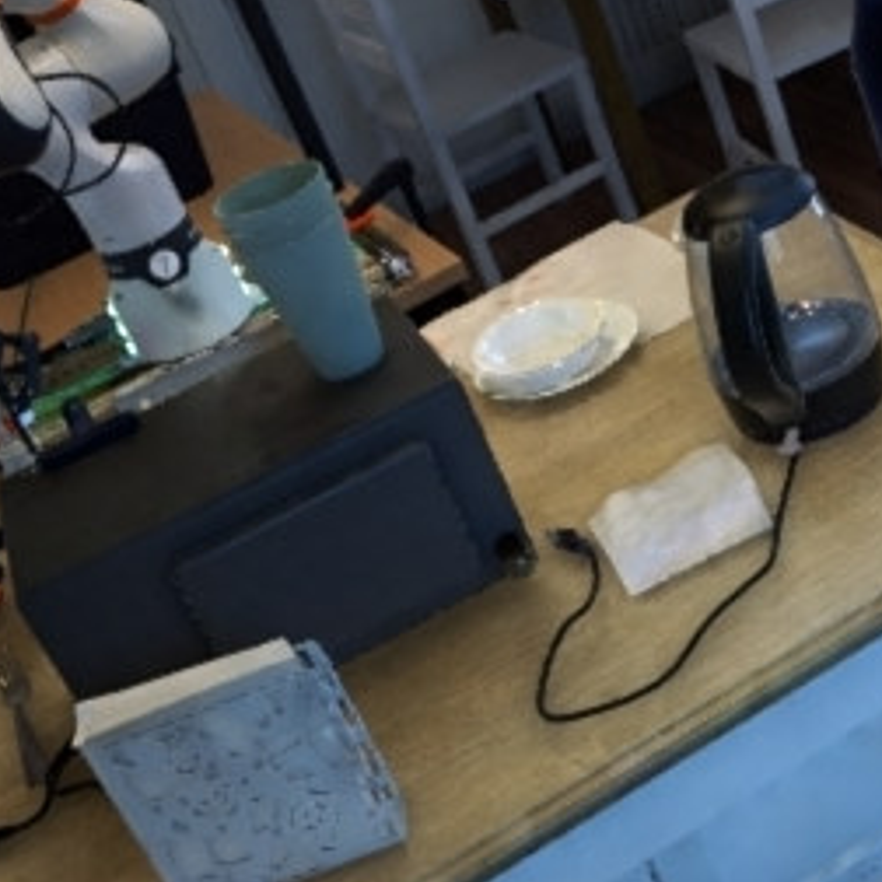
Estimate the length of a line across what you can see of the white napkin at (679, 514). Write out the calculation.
Real span ≈ 13.6 cm
Opposite edges: (606, 551), (752, 478)
Apparent span = √((752 - 606)² + (551 - 478)²) = 163 px
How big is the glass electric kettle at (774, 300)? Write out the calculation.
Real span ≈ 22.9 cm
Opposite edges: (713, 178), (835, 422)
Apparent span = √((835 - 713)² + (422 - 178)²) = 273 px
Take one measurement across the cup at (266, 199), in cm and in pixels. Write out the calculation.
Real span ≈ 8.7 cm
Opposite edges: (220, 223), (325, 171)
Apparent span = √((325 - 220)² + (223 - 171)²) = 117 px
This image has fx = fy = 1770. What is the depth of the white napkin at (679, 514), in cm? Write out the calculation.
Depth = focal length · real span / apparent span = 1770 · 13.6 / 163 = 147.7 cm
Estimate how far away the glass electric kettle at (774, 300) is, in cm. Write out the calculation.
Depth = focal length · real span / apparent span = 1770 · 22.9 / 273 = 148.5 cm
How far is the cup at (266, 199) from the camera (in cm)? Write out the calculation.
Depth = focal length · real span / apparent span = 1770 · 8.7 / 117 = 131.6 cm
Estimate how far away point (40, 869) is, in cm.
134.1
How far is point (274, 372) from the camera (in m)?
1.457
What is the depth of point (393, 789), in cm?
126.7
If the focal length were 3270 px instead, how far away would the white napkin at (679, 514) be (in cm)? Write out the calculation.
Depth = focal length · real span / apparent span = 3270 · 13.6 / 163 = 272.8 cm
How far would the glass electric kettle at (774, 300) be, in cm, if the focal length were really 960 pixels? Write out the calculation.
Depth = focal length · real span / apparent span = 960 · 22.9 / 273 = 80.5 cm
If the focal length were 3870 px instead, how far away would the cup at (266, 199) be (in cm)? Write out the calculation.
Depth = focal length · real span / apparent span = 3870 · 8.7 / 117 = 287.8 cm
